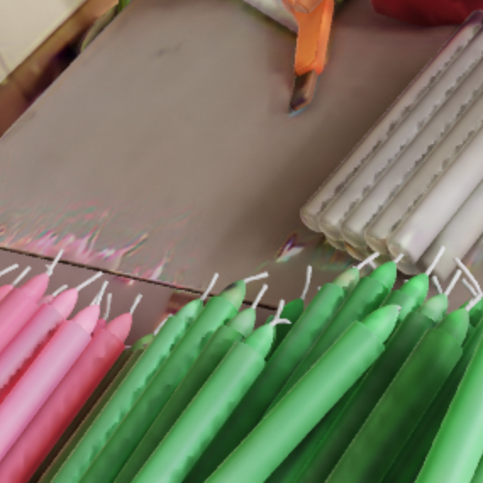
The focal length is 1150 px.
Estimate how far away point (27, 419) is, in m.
0.772
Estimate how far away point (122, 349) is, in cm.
81.6
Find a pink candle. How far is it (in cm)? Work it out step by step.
Pixel: (33, 456)
Edge pixels: (58, 384), (84, 404)
Size in pixels = √((84 - 58)² + (404 - 384)²) = 33 px
Real size ≈ 2.2 cm
Depth = focal length × real size / size in pixels = 1150 × 2.2 / 33 = 76.7 cm
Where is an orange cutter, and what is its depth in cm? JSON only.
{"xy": [304, 61], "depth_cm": 102.5}
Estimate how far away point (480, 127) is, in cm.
79.4
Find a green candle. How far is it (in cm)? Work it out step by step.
Pixel: (319, 397)
Edge pixels: (293, 386), (324, 415)
Size in pixels = √((324 - 293)² + (415 - 386)²) = 42 px
Real size ≈ 2.2 cm
Depth = focal length × real size / size in pixels = 1150 × 2.2 / 42 = 60.2 cm
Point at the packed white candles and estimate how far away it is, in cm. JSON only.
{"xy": [453, 129], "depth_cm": 80.5}
